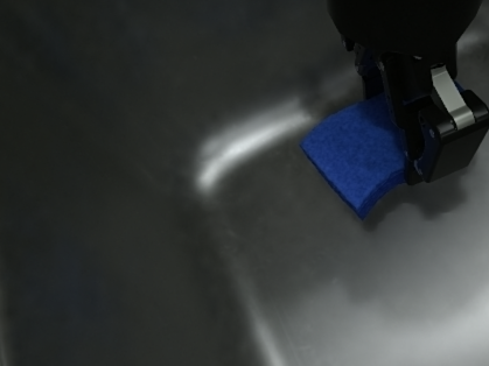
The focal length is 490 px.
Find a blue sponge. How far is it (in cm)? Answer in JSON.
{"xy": [364, 140], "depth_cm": 33.1}
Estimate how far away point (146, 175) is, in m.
0.390
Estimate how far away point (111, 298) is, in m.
0.253
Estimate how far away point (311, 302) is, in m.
0.383
